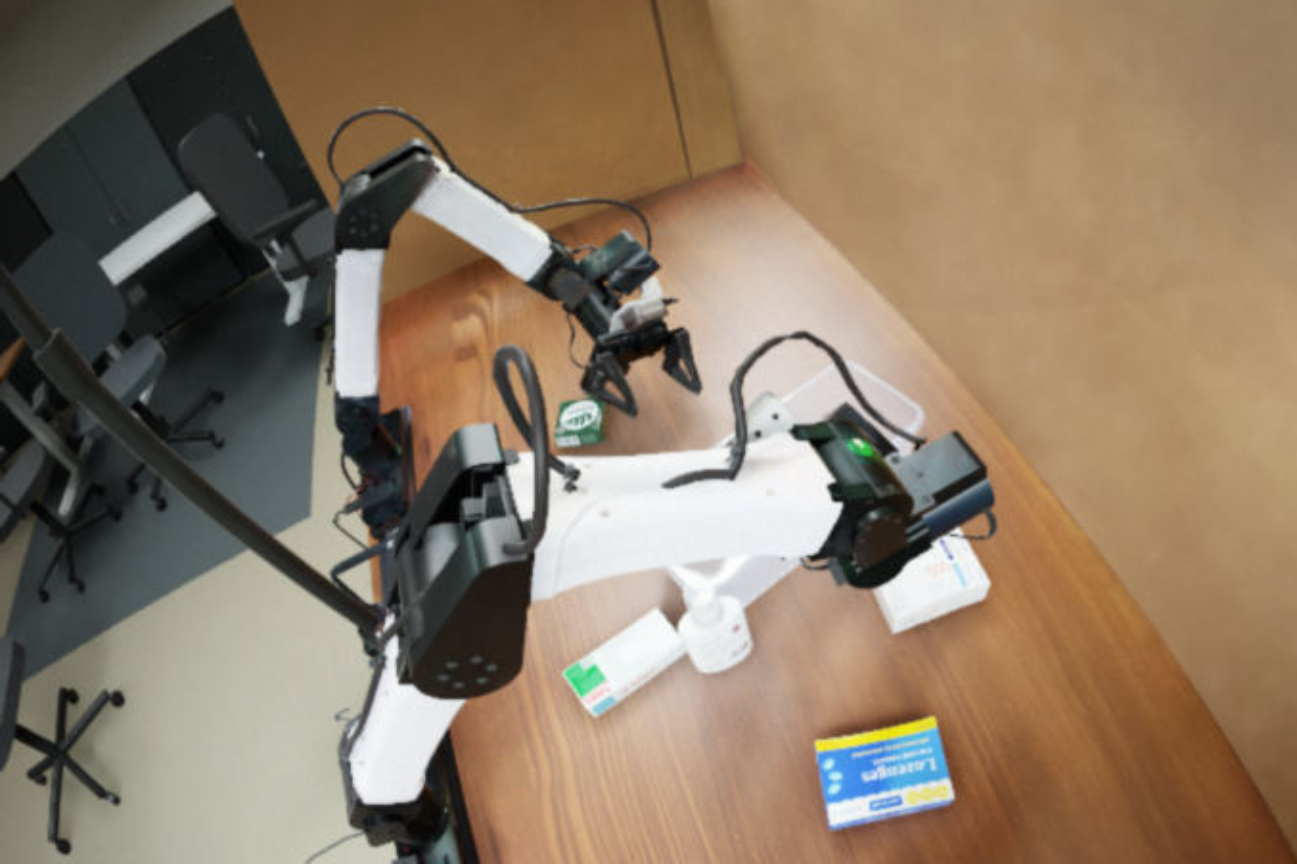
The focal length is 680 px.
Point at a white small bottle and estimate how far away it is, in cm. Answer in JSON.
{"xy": [719, 638], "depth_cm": 60.6}
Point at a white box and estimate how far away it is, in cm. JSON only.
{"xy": [658, 652], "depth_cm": 65.7}
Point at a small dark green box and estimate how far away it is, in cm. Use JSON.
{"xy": [587, 420], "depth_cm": 86.0}
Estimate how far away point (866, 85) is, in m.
0.71
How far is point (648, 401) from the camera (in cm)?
90.4
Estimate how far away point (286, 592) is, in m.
1.73
